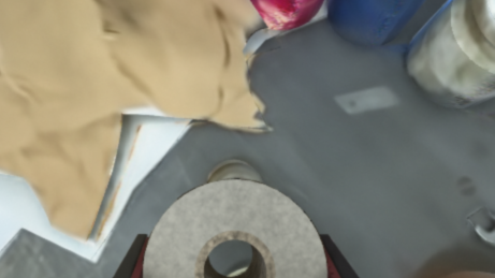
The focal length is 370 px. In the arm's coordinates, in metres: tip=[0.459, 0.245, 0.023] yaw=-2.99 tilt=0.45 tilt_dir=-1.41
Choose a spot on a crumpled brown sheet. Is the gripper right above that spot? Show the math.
Crumpled brown sheet: at (25, 41)
Where the gripper would land: (228, 235)
Error right in the image: about -0.160 m
Error up in the image: about 0.151 m
Image right, in the arm's axes = (cos(yaw), sin(yaw)) = (cos(-2.99), sin(-2.99)) = (-0.989, -0.151)
Image up, in the arm's axes = (-sin(yaw), cos(yaw)) = (0.151, -0.989)
Move = error right * image right + error up * image up = -0.160 * (-0.989, -0.151) + 0.151 * (0.151, -0.989) = (0.181, -0.125) m
Goal = tip + move = (0.459, 0.245) + (0.181, -0.125) = (0.640, 0.120) m
Distance to move = sqrt(0.181^2 + (-0.125)^2) = 0.220 m
Lined up (within 0.02 m)? 0.220 >= 0.02, so no
